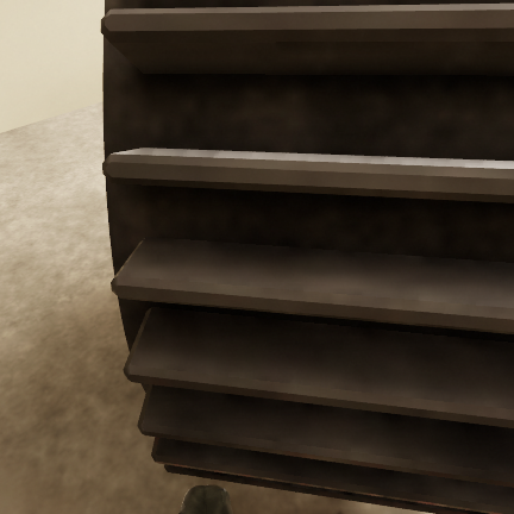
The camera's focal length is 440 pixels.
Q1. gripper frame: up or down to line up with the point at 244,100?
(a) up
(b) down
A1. a

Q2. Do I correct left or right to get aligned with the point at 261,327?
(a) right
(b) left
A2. a

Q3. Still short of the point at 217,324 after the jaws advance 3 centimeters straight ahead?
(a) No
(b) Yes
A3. a

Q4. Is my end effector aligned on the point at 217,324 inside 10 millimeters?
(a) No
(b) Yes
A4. a

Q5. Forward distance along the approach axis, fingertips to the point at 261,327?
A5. 0.015 meters

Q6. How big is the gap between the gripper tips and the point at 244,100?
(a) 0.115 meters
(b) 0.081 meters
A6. b

